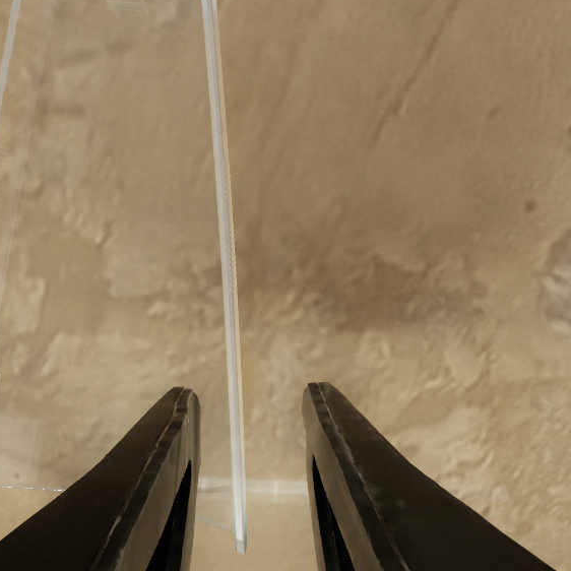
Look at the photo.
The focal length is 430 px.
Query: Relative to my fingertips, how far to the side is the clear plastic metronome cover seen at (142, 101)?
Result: 0.026 meters to the left
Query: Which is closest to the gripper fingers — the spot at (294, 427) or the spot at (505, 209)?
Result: The spot at (294, 427)
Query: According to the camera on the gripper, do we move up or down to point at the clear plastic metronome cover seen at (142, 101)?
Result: Up
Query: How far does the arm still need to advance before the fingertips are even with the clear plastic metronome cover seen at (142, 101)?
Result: 0.037 meters
